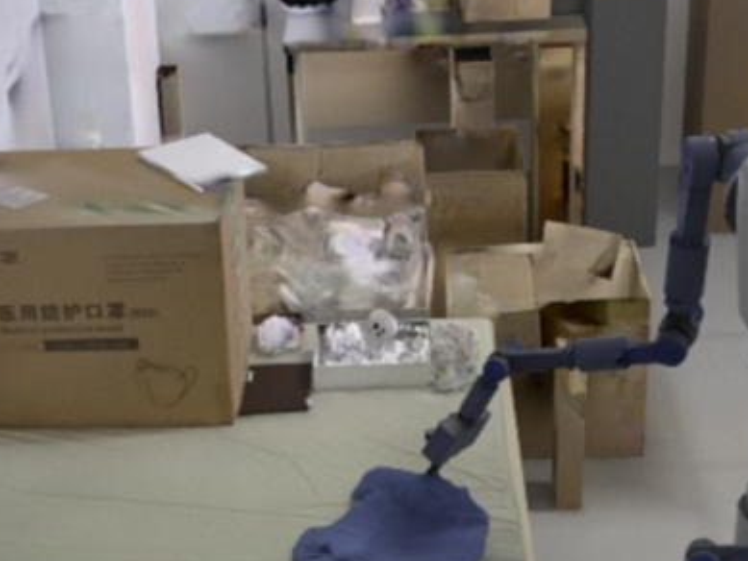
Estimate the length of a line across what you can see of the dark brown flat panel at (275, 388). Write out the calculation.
Real size ≈ 15.9 cm
Edges: (244, 389), (311, 387)
Apparent size = sqrt((311 - 244)^2 + (389 - 387)^2) = 67 px
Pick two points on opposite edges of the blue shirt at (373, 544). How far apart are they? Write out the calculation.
Real size ≈ 36.9 cm
Edges: (299, 537), (482, 556)
Apparent size = sqrt((482 - 299)^2 + (556 - 537)^2) = 184 px
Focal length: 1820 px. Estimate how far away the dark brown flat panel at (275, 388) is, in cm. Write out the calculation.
Depth = focal length * real size / apparent size = 1820 * 15.9 / 67 = 431.9 cm
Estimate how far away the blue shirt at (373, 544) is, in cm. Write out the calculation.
Depth = focal length * real size / apparent size = 1820 * 36.9 / 184 = 365.0 cm
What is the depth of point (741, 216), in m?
2.882
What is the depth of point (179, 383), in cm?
411.3
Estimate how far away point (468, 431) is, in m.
3.619
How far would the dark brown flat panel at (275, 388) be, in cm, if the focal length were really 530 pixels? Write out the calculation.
Depth = focal length * real size / apparent size = 530 * 15.9 / 67 = 125.8 cm
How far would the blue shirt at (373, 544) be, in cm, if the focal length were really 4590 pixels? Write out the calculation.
Depth = focal length * real size / apparent size = 4590 * 36.9 / 184 = 920.5 cm
